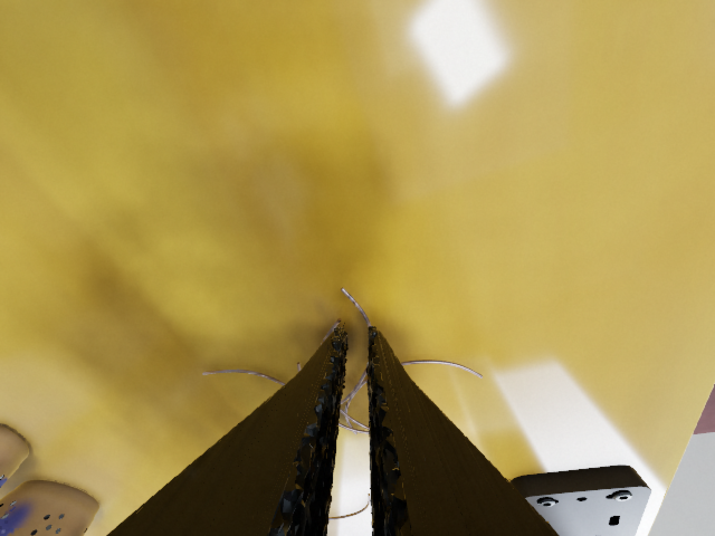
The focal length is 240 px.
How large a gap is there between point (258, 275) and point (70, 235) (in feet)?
0.225

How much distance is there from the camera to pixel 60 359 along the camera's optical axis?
0.392 feet

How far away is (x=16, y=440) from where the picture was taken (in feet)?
0.496

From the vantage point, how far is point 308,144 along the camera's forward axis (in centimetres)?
7.1

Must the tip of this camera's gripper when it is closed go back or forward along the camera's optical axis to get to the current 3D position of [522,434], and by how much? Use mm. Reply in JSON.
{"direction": "forward", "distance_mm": 35}

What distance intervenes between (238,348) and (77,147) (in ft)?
0.291

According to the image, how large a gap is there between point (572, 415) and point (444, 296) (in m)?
0.104

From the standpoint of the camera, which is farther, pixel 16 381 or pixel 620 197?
pixel 16 381

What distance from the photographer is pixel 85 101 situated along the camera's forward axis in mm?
69

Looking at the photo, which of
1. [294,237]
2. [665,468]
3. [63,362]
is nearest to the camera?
[294,237]

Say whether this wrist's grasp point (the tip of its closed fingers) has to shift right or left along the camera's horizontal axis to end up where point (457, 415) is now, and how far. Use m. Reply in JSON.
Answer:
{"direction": "right", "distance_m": 0.053}

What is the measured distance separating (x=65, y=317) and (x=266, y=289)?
9.5cm

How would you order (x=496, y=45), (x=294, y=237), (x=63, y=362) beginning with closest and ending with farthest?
(x=496, y=45) < (x=294, y=237) < (x=63, y=362)

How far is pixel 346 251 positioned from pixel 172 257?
6.6cm

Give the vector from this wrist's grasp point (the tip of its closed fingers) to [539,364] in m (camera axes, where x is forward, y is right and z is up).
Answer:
(0.011, 0.081, -0.014)

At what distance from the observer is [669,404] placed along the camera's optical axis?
0.116 metres

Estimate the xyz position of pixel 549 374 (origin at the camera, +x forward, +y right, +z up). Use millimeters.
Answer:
(110, 88, -49)

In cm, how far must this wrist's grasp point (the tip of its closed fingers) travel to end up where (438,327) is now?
3.4

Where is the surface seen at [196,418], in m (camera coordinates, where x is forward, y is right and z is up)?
(0.138, -0.092, -0.086)

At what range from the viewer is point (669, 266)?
0.084 metres

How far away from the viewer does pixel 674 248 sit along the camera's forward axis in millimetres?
81

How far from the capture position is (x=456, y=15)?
0.057 m

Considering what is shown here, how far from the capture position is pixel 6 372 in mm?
126

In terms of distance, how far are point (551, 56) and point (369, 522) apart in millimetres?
292

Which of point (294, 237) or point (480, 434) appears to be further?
point (480, 434)

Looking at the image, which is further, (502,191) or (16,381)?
(16,381)

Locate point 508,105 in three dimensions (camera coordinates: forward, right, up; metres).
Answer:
(0.065, 0.041, 0.044)
